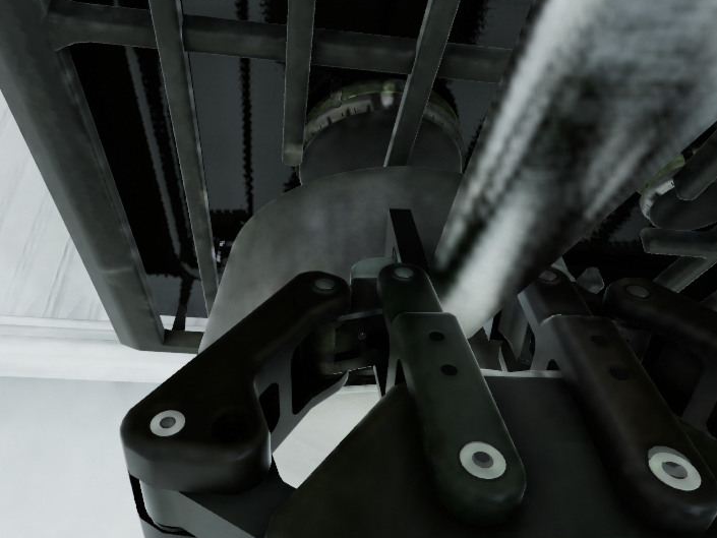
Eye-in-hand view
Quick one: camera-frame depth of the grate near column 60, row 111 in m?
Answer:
approximately 0.230 m
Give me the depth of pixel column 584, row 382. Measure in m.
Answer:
approximately 0.090 m
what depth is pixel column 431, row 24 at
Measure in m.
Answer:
approximately 0.201 m
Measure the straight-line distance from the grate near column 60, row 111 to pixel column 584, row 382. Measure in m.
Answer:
approximately 0.235 m
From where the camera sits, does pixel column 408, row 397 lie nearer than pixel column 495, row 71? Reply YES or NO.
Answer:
YES
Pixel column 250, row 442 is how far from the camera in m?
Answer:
approximately 0.079 m
